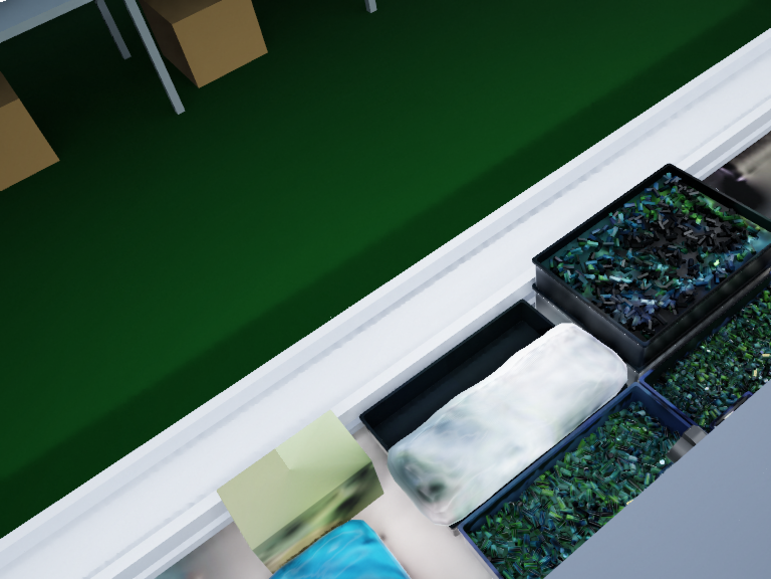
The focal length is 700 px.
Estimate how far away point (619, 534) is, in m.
0.230
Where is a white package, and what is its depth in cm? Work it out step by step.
Location: (471, 441)
Edge pixels: (408, 497), (602, 343)
Apparent size = sqrt((602 - 408)^2 + (497 - 343)^2) = 248 px
True size: about 42.8 cm
Distance from the camera = focal length * true size / apparent size = 700 * 42.8 / 248 = 120.8 cm
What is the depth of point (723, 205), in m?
1.356
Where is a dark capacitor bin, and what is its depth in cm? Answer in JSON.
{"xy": [733, 309], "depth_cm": 128.8}
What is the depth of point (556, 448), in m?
1.156
